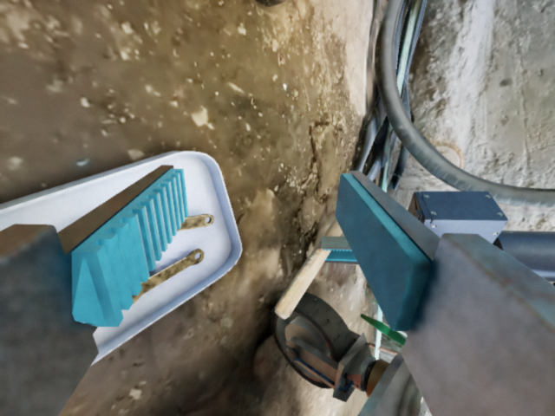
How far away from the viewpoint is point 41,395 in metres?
0.04

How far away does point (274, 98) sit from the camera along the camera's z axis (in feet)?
1.47

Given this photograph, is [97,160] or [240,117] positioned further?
[240,117]

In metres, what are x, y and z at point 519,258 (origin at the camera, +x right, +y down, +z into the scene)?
(0.259, 0.054, 0.286)

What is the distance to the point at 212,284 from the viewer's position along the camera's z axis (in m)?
0.42

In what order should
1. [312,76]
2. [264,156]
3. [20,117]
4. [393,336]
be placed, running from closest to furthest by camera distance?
[20,117]
[264,156]
[312,76]
[393,336]

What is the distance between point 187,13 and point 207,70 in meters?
0.06

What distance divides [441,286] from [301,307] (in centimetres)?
43.0

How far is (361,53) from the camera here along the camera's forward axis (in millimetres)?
619

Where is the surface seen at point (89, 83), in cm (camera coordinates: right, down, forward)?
(-18.8, -12.5, 26.9)

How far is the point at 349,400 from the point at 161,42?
42.49 inches

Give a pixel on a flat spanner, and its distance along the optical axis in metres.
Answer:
(172, 269), 0.338 metres

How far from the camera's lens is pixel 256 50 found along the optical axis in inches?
16.05

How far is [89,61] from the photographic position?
0.27 m

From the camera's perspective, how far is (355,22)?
58.3cm

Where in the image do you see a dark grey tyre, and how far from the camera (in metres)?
[533, 198], 0.542 metres

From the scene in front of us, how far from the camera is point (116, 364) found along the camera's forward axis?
1.080 feet

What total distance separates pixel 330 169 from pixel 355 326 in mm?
524

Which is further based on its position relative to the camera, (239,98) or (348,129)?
(348,129)
